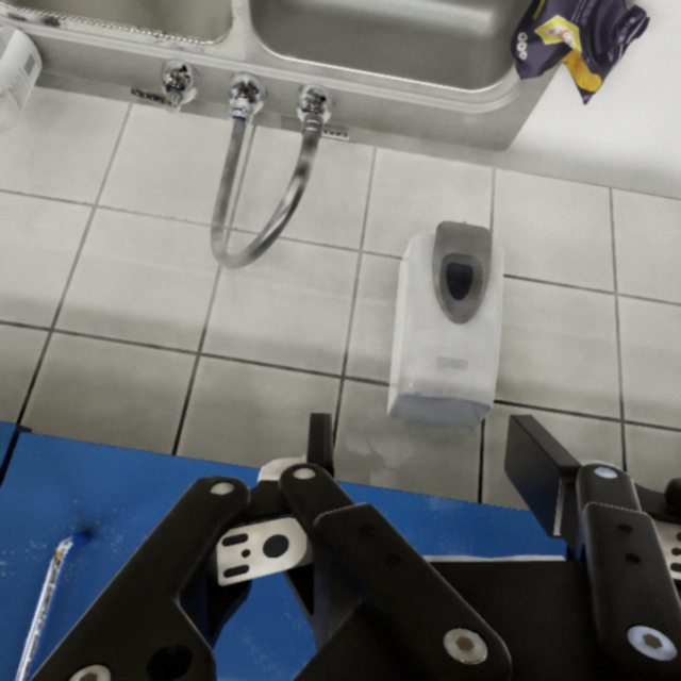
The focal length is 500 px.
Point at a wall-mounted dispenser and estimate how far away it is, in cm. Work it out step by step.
Location: (465, 267)
Edge pixels: (432, 271), (490, 274)
Apparent size = sqrt((490 - 432)^2 + (274 - 271)^2) = 58 px
Real size: about 7.7 cm
Distance = focal length * real size / apparent size = 500 * 7.7 / 58 = 66.4 cm
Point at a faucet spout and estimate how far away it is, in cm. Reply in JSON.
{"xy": [217, 242], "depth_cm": 64.0}
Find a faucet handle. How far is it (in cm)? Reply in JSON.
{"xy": [175, 100], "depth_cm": 71.7}
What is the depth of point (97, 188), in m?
0.76
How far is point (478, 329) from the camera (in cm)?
63.6
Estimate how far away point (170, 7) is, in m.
0.71
